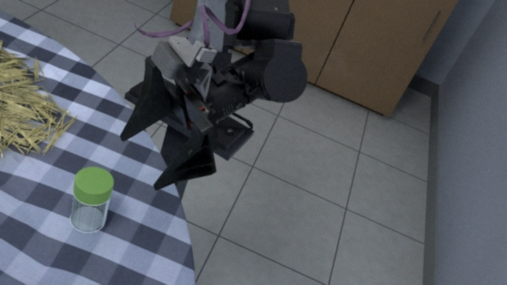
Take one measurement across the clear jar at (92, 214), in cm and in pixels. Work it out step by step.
True size: about 4.6 cm
Opposite edges: (71, 211), (106, 216)
Size in the image = sqrt((106 - 71)^2 + (216 - 211)^2) = 35 px
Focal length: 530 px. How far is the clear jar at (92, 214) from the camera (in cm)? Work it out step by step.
Distance from the camera = focal length * true size / size in the image = 530 * 4.6 / 35 = 69.7 cm
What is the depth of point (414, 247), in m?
2.040
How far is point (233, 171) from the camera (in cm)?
205.1
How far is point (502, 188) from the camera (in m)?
1.637
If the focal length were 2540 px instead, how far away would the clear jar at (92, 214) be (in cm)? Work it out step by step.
Distance from the camera = focal length * true size / size in the image = 2540 * 4.6 / 35 = 333.8 cm
